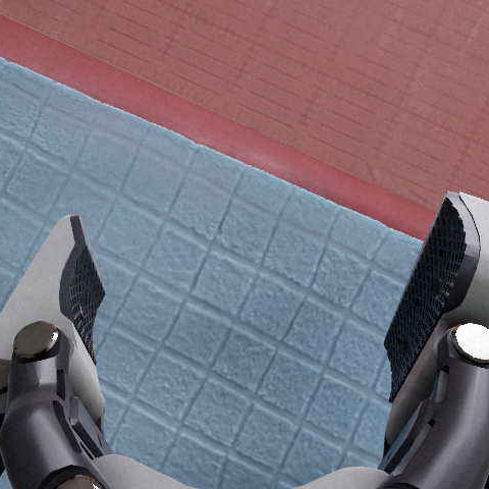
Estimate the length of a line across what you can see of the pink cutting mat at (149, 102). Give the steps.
Physical size ≈ 2.4 cm
Edges: (143, 119), (157, 85)
Apparent size = √((157 - 143)² + (119 - 85)²) = 37 px
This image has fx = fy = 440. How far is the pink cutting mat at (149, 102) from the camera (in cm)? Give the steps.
Depth = focal length × physical size / apparent size = 440 × 2.4 / 37 = 28.5 cm
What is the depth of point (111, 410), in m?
0.271
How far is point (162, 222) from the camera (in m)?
0.275
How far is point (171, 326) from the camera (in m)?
0.272
